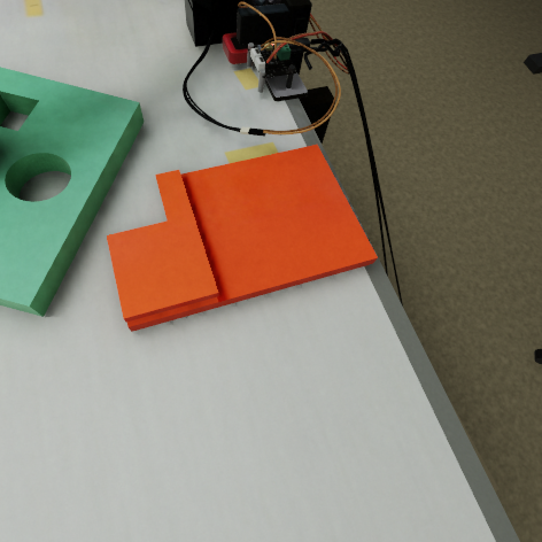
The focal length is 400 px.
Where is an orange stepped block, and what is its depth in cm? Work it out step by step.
Location: (223, 232)
Edges: (111, 262), (345, 196)
Span in pixels = √((345 - 111)² + (262 - 196)²) = 243 px
Actual span ≈ 17.2 cm
Depth = focal length · actual span / span in pixels = 400 · 17.2 / 243 = 28.3 cm
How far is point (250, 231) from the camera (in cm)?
27.9
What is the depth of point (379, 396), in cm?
25.0
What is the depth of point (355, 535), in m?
0.216
